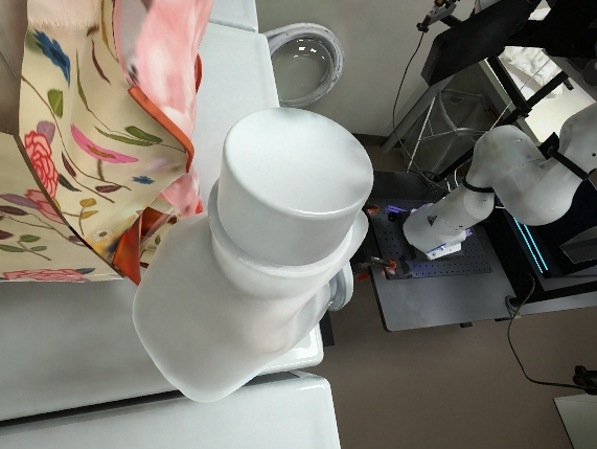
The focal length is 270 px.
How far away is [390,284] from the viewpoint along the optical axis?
884mm

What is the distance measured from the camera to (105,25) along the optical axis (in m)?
0.134

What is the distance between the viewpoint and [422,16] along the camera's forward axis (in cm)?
149.3

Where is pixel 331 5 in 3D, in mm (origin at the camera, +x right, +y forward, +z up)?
(156, 1355, 1054)

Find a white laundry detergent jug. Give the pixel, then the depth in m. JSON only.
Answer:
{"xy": [185, 287], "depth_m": 0.121}

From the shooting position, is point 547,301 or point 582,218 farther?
point 547,301

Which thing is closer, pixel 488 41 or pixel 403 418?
pixel 488 41

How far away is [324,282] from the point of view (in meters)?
0.135

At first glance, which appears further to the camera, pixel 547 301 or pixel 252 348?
pixel 547 301

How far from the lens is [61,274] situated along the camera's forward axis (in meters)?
0.224

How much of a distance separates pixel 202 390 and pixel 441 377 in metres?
1.889

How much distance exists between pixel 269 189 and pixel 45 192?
9.09 inches

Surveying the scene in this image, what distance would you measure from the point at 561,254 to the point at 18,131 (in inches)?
52.44

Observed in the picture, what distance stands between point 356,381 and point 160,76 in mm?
1630

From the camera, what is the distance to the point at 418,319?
2.809ft

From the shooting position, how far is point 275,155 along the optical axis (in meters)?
0.079

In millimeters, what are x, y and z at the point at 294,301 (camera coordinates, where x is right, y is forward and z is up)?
(-2, 118, -33)

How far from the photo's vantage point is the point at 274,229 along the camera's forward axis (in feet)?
0.246
